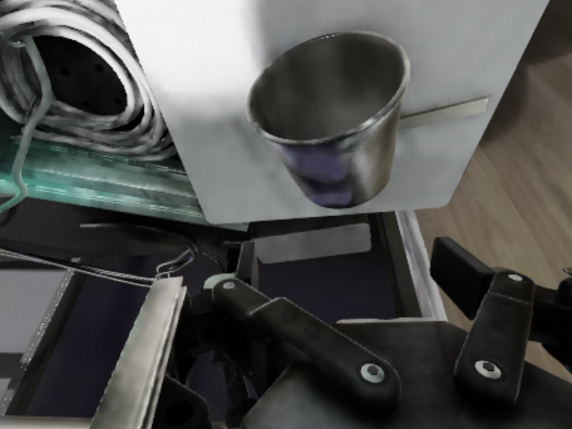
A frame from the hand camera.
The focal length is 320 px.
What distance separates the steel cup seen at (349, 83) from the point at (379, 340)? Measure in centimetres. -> 13.6 centimetres
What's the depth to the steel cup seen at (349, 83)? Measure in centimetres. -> 17.3 centimetres
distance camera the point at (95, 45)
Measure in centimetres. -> 19.1 centimetres
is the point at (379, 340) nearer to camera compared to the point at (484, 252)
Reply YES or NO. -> YES
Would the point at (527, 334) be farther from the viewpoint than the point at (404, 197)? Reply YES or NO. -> NO
